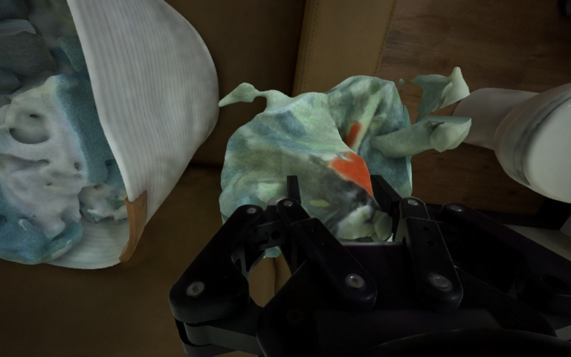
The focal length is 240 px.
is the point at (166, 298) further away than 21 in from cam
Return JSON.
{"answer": false}
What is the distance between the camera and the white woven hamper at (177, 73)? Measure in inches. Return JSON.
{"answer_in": 13.9}
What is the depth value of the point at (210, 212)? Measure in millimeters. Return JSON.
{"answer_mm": 504}
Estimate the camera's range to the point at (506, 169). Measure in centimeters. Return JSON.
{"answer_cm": 72.0}
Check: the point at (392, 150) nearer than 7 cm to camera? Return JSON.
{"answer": false}
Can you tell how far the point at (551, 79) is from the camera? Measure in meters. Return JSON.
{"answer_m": 0.971}
